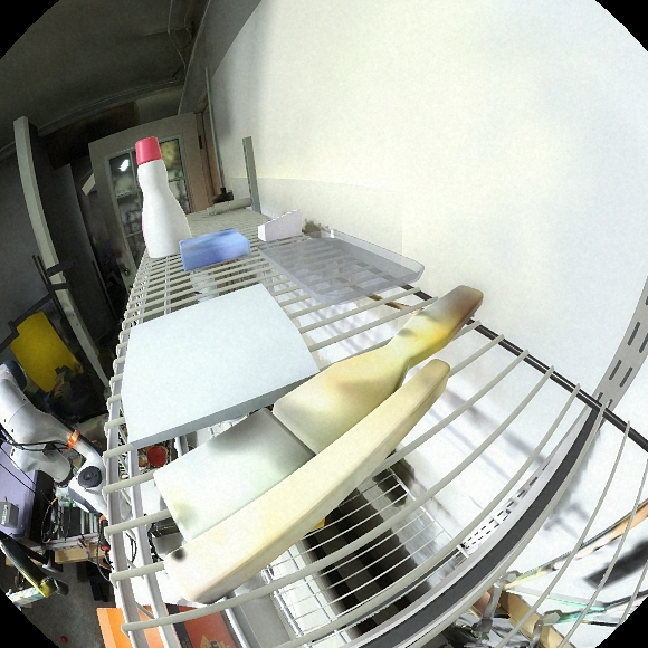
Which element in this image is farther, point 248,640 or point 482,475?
point 482,475

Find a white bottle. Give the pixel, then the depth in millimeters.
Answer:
[155, 216], 411 millimeters

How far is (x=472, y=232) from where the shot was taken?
0.244 meters

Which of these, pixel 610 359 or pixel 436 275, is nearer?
pixel 610 359

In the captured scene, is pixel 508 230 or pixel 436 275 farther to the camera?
pixel 436 275

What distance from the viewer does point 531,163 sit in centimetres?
16.2

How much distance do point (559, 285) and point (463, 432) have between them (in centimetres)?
24.4

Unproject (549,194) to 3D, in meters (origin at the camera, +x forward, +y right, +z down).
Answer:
(0.160, 0.173, -0.100)

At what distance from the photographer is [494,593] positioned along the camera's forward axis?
273 mm

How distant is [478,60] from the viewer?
5.83 inches

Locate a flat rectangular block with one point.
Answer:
(180, 361)

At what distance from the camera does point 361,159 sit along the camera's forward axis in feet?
1.124

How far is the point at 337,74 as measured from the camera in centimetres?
30.0

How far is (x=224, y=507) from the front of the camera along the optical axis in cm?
9.5

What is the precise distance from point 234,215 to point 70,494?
85.2 centimetres

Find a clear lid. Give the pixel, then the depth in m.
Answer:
(339, 275), 0.311 m

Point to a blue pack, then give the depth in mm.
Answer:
(229,245), 380 mm

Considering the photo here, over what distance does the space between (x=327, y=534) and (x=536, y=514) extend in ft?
5.328

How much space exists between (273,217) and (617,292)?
72.4cm

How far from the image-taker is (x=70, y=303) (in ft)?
5.208

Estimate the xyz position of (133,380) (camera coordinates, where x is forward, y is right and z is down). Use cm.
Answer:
(15.1, -11.8, 3.5)
